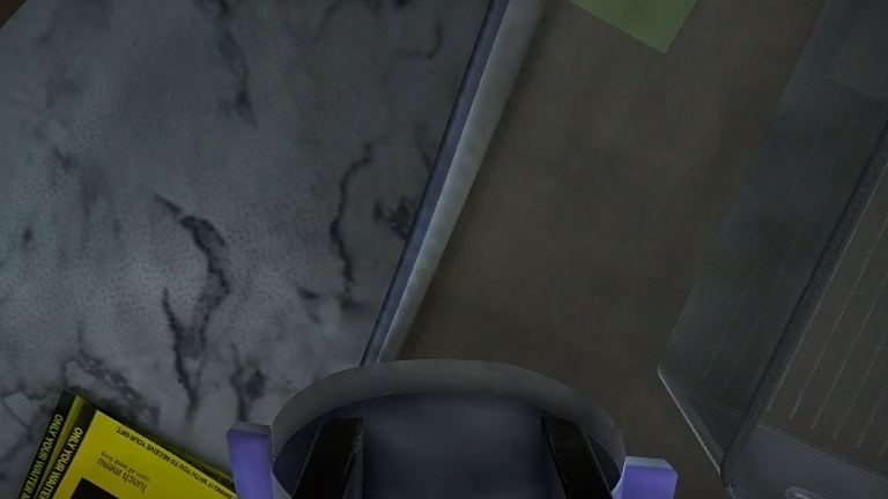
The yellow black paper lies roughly 315 millimeters from the fingertips.
